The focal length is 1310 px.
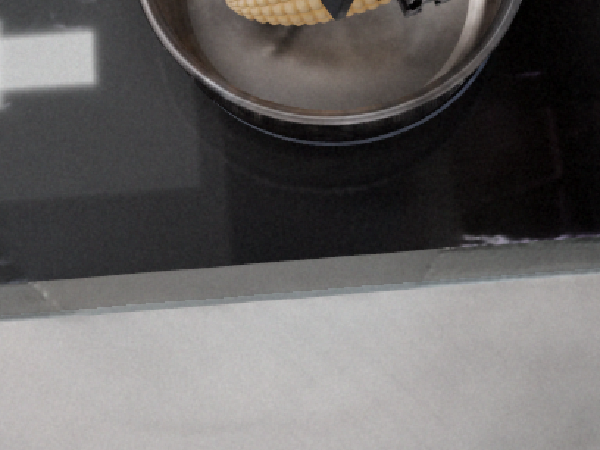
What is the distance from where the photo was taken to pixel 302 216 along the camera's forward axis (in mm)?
333

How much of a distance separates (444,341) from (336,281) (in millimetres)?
31

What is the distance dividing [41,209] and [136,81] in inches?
1.63

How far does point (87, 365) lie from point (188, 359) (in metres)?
0.025

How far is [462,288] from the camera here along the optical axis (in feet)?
1.091

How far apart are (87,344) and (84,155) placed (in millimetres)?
49

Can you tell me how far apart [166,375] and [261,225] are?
44 mm

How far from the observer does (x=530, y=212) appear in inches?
13.12

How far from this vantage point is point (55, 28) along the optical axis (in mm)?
346

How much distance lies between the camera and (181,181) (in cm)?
33.5

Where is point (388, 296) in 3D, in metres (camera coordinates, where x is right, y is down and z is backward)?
(0.023, 0.018, -0.332)

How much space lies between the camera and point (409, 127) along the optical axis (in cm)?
33.9

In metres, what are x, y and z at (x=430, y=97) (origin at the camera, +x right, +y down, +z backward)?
(0.031, -0.030, -0.309)

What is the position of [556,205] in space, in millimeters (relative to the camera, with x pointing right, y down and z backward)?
(66, -5, -334)

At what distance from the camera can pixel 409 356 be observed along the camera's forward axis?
32.8 cm

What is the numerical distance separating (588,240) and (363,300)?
0.194 ft

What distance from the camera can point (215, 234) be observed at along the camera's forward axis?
0.332m

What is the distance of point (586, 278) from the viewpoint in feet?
1.093
